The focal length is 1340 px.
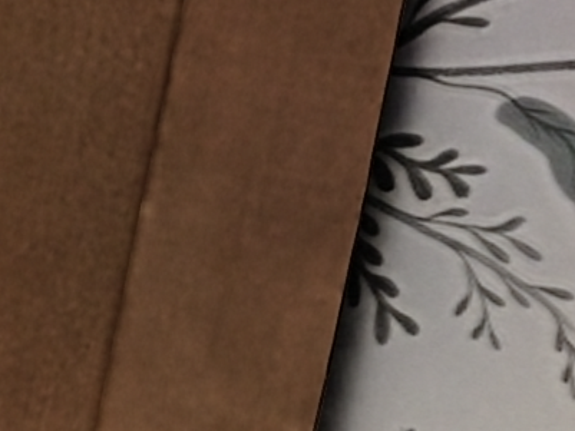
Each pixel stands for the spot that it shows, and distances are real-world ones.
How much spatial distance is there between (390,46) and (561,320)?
5.6 centimetres

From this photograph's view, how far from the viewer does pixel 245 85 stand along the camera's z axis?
0.251m

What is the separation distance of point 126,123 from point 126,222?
0.019 meters

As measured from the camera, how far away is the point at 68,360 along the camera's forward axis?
26.6 cm

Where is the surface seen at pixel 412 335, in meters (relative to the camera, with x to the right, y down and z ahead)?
(0.022, 0.022, 0.240)

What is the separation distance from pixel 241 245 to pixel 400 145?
0.113 feet

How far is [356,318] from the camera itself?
24.5 centimetres

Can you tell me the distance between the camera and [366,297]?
245 millimetres

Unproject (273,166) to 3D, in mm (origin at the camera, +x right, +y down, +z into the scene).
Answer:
(-3, -9, 246)

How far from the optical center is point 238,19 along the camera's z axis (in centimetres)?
25.3

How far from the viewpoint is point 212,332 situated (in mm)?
249

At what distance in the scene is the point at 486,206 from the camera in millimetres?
236

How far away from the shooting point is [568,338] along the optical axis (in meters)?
0.228

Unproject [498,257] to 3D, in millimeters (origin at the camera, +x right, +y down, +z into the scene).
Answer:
(37, 7, 235)

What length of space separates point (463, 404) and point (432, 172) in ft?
0.137

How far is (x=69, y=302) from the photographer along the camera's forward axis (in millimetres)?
267
